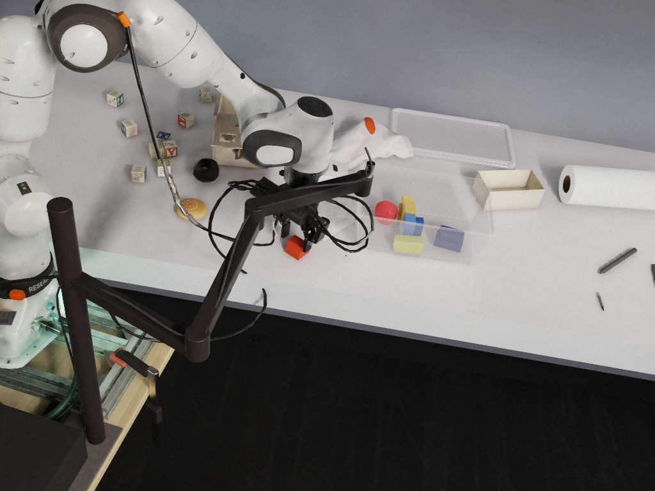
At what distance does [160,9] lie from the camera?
3.942ft

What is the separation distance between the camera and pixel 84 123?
1.926 m

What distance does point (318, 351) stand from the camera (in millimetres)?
2831

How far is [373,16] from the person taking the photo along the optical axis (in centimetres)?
198.0

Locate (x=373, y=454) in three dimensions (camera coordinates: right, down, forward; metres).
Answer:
(0.156, 0.704, 2.533)

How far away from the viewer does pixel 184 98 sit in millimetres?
2068

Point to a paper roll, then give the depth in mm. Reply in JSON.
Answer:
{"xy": [641, 195], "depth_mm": 1870}

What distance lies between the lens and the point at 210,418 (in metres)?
2.560

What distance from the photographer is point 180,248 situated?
1.633 m

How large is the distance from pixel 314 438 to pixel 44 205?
1.534m

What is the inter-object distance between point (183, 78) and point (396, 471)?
1.670 meters

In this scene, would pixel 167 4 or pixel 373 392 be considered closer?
pixel 167 4

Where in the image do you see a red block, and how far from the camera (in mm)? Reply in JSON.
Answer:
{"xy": [293, 248], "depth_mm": 1645}

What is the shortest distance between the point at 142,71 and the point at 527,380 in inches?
69.82

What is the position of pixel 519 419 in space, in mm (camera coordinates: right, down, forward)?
(694, 627, 2711)

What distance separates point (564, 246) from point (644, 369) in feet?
1.097

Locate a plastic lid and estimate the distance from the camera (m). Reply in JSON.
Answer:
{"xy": [496, 148], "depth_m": 2.060}

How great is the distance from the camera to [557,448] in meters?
2.637

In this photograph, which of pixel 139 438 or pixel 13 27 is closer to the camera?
pixel 13 27

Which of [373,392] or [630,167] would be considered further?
[373,392]
